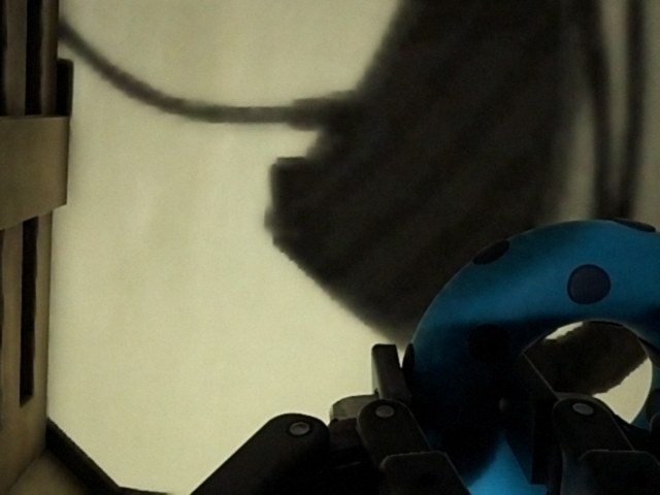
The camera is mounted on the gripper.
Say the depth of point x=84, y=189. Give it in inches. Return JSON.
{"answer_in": 7.8}
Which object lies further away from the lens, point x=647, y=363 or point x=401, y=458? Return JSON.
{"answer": "point x=647, y=363"}
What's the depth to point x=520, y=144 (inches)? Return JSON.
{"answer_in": 7.6}
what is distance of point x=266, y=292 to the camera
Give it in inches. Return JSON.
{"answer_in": 8.1}
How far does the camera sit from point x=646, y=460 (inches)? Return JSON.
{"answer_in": 3.8}
